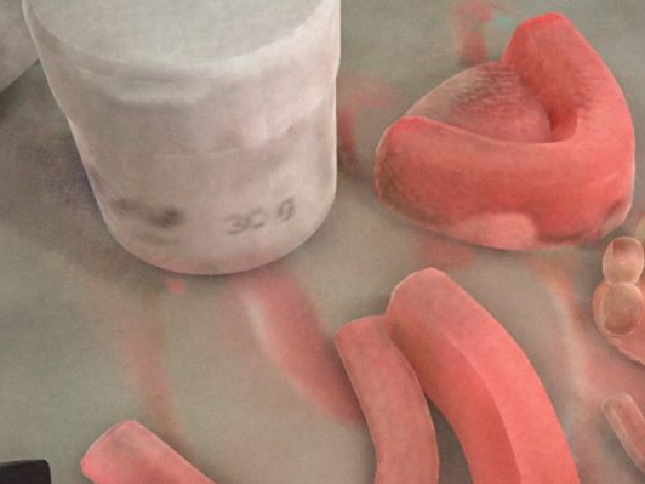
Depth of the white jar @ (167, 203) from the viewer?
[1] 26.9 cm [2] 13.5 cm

[2] 13.5 cm

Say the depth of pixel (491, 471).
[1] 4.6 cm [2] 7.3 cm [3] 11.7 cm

[3] 11.7 cm

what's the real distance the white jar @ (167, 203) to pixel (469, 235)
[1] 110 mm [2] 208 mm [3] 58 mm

[3] 58 mm

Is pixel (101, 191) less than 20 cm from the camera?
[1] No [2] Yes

[2] Yes

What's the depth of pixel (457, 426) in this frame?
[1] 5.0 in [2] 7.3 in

[1] 5.0 in

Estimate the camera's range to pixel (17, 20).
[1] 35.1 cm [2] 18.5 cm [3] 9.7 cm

[2] 18.5 cm

